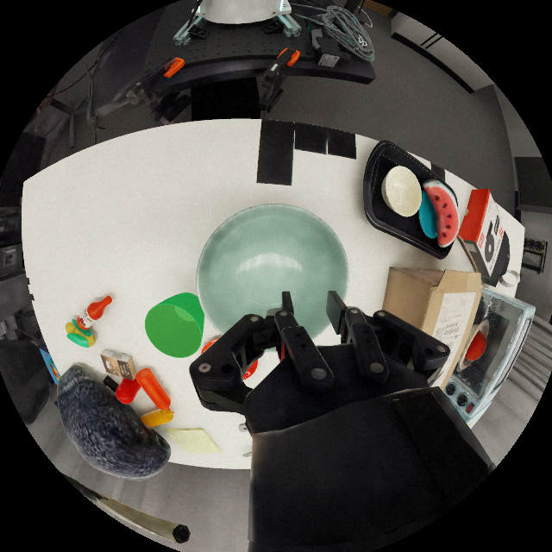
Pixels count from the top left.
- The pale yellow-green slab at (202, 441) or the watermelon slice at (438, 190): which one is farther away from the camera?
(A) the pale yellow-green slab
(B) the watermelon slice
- A
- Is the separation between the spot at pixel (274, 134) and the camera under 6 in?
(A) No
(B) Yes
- A
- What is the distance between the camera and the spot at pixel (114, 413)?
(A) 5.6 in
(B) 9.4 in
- B
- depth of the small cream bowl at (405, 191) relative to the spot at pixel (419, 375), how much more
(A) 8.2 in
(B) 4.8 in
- A
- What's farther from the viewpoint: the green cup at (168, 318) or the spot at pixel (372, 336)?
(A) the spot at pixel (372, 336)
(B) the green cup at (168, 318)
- B
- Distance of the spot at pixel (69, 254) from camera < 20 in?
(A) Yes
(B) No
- A
